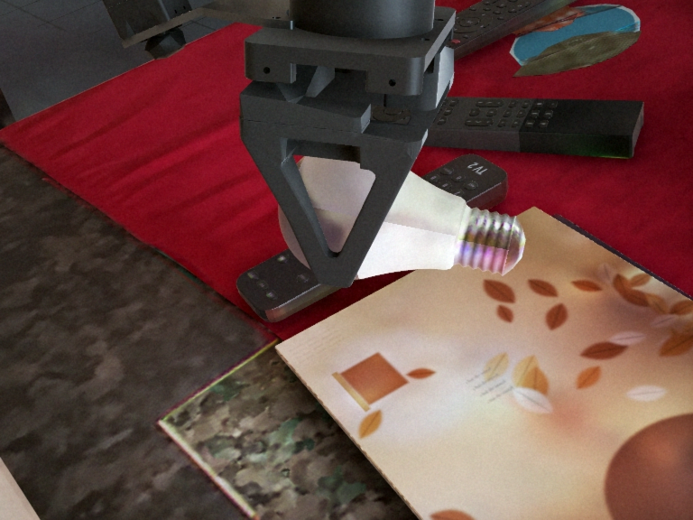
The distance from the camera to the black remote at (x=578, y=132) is 20.1 inches.
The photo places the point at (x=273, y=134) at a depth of 12.2 inches.
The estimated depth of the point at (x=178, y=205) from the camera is 22.0 inches.
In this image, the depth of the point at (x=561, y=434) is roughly 13.6 inches.
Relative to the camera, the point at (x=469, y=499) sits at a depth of 12.9 inches.
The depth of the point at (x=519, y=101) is 21.8 inches.
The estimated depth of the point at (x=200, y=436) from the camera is 15.6 inches.
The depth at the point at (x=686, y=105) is 21.4 inches.
